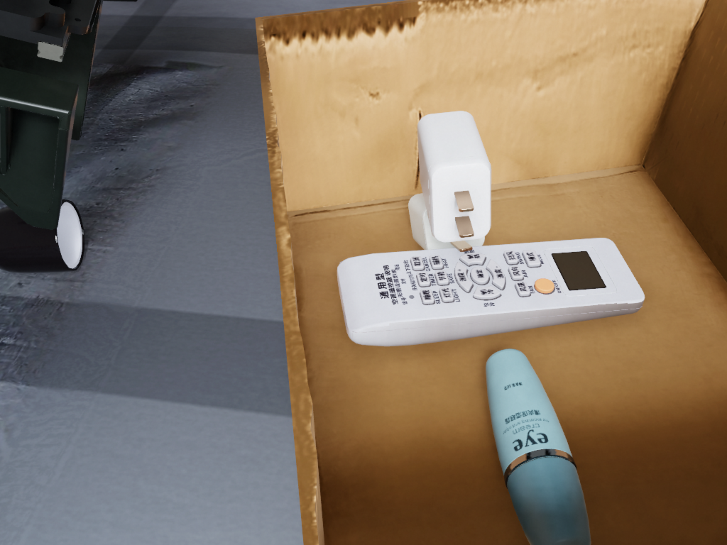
What's the camera depth reading for the white air conditioner remote located at column 463, row 282 in cm? Reply in plain English. Answer: It's about 37.2 cm away.
More than 22 cm between the camera and the light blue cosmetic bottle located at column 510, row 393? (Y/N) Answer: Y
How far is the white charger block located at column 460, row 182 from the light blue cosmetic bottle located at column 510, row 393 in cm? Reply in plain English. Answer: I'd say 9.0 cm.
The spot at column 428, row 427 and the spot at column 608, row 251: which of them is farther from the lens? Reply in plain English. Answer: The spot at column 608, row 251 is farther.
Is the white charger block located at column 460, row 182 out past 20 cm from the camera? (Y/N) Answer: Y
